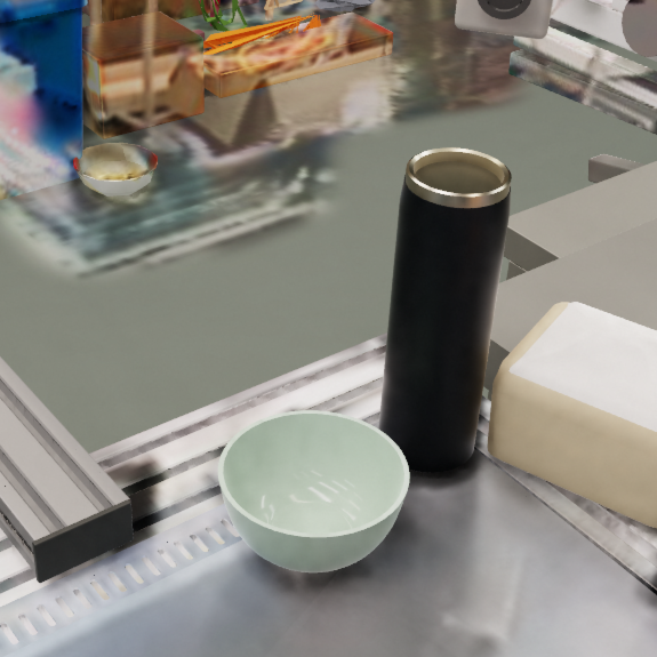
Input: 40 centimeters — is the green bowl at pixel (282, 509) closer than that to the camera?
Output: No.
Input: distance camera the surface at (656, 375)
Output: 72.1 centimeters.
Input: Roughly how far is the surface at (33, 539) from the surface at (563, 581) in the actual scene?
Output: 30.3 centimeters.
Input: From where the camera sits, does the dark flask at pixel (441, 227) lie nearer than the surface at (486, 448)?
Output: Yes.
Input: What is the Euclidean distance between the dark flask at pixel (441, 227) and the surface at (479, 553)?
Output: 19.8 centimeters.
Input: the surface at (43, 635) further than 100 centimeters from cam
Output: No.
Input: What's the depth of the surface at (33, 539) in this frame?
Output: 66.7 centimeters.
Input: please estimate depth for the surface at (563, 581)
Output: 71.2 centimeters.
